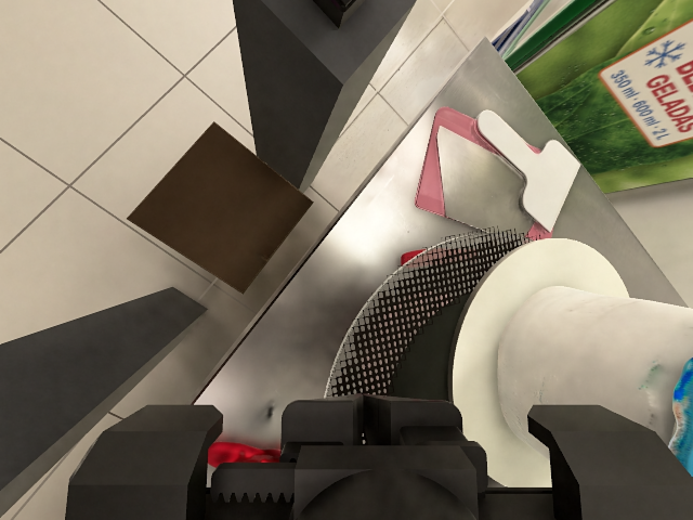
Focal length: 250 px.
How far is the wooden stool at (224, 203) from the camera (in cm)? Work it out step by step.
True size: about 25.6 cm
Edge pixels: (184, 256), (259, 159)
Size in pixels = sqrt((259 - 184)^2 + (256 - 159)^2) = 123 px
Depth = focal length * true size / size in pixels = 250 * 25.6 / 123 = 52.0 cm
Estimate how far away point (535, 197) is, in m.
0.327
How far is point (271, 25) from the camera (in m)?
0.258
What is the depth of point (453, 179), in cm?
29.7
